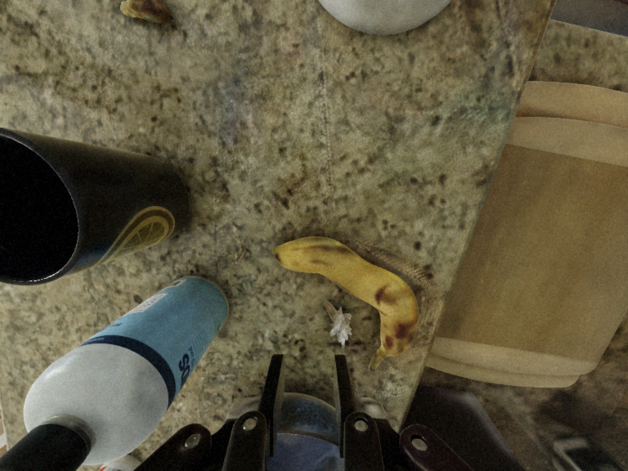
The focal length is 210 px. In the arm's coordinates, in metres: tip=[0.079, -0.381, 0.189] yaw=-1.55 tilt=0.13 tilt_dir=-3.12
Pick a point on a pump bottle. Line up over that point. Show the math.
Pump bottle: at (161, 356)
Spot straight below the gripper: (311, 287)
Gap right in the image: about -0.092 m
Gap up in the image: about 0.001 m
Image right, in the arm's axes = (cos(yaw), sin(yaw)) = (cos(-1.55), sin(-1.55)) = (0.021, -1.000)
Image up, in the arm's axes = (-sin(yaw), cos(yaw)) = (1.000, 0.021)
Move = gap right * image right + gap up * image up = -0.092 * (0.021, -1.000) + 0.001 * (1.000, 0.021) = (-0.001, 0.092) m
Goal = tip + move = (0.079, -0.381) + (-0.001, 0.092) = (0.078, -0.289) m
Distance to move = sqrt((-0.001)^2 + 0.092^2) = 0.092 m
Lined up before moving (within 0.02 m)? 0.092 >= 0.02, so no
